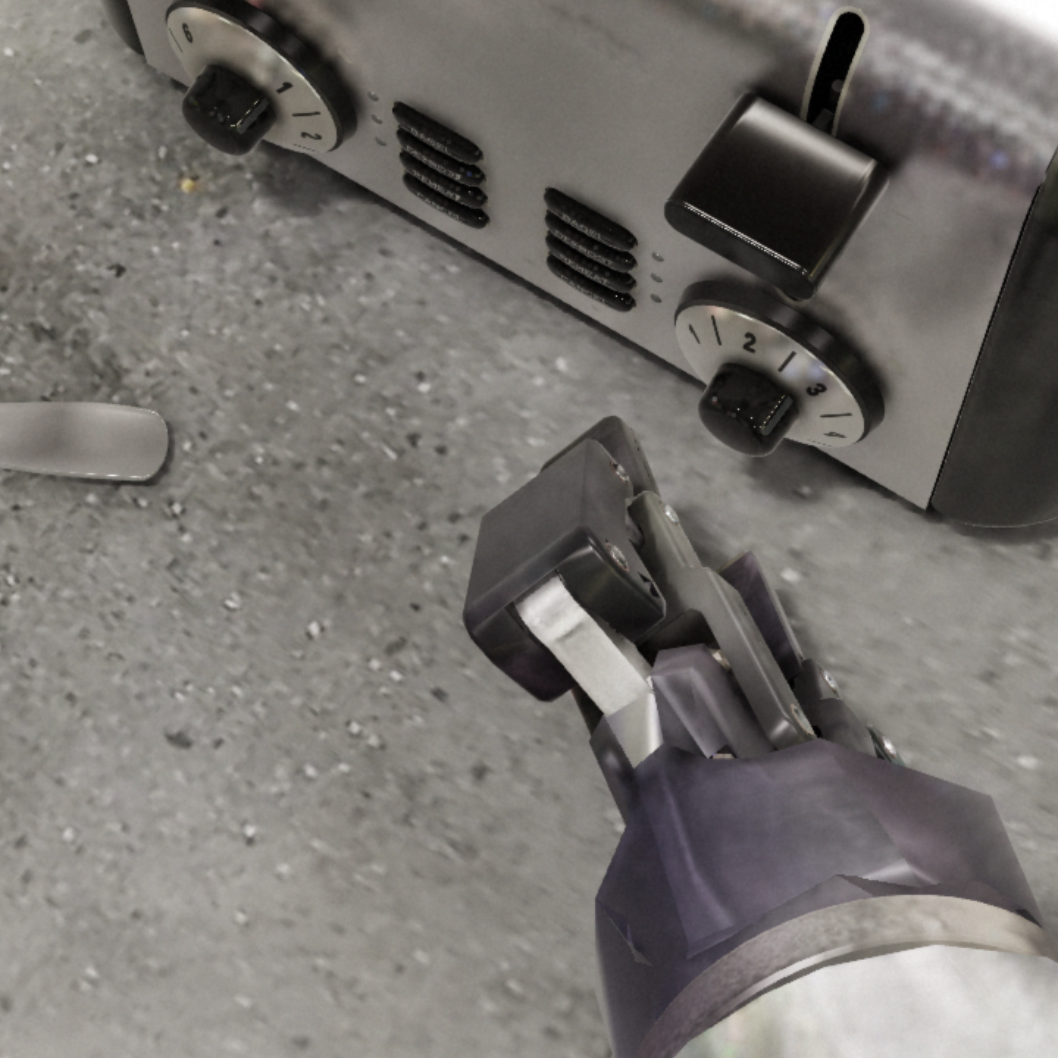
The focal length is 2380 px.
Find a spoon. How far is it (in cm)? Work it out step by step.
Position in the image: (115, 426)
Opposite edges: (0, 467), (4, 402)
Span in pixels = √((4 − 0)² + (467 − 402)²) = 65 px
Physical span ≈ 1.6 cm
Distance from the camera = focal length × physical span / span in pixels = 2380 × 1.6 / 65 = 58.6 cm
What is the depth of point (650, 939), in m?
0.369
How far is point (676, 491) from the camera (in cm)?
56.1
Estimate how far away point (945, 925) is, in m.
0.346
